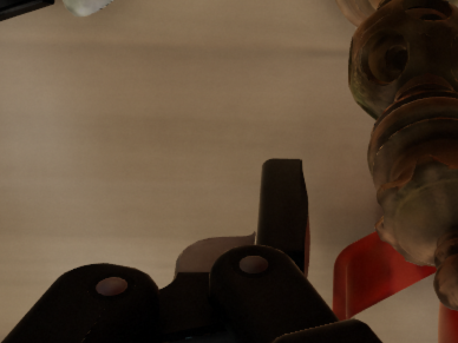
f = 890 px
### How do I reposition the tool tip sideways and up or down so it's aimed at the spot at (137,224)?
7.7 cm to the left, 6.7 cm down

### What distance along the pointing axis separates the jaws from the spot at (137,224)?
12.0 cm

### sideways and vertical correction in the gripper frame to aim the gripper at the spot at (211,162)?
5.1 cm to the left, 4.1 cm down

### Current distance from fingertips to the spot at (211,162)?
13.0 cm

